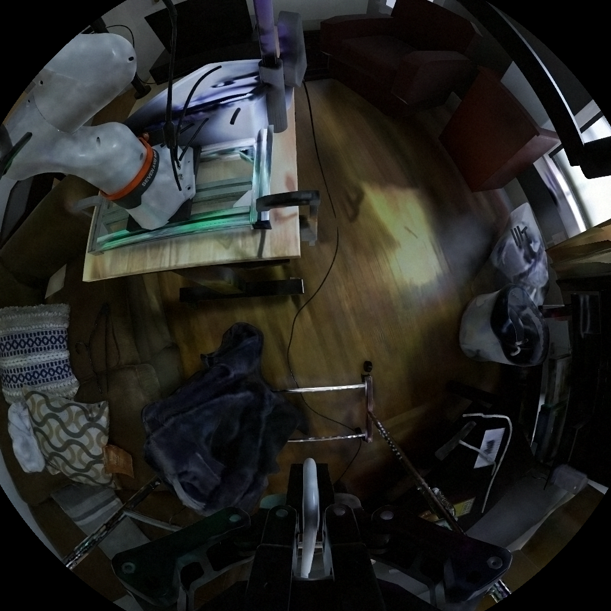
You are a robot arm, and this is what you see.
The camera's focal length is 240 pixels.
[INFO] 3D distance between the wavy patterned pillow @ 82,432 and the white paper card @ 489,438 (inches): 63.7
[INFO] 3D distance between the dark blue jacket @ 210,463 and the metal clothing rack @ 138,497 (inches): 8.7
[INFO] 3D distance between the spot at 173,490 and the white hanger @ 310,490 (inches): 22.5
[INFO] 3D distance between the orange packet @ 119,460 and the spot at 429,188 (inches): 84.2
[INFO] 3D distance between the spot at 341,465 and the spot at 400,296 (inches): 38.2
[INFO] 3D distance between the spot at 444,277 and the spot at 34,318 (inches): 80.5
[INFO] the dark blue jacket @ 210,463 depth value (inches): 19.9
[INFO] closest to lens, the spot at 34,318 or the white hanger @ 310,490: white hanger @ 310,490
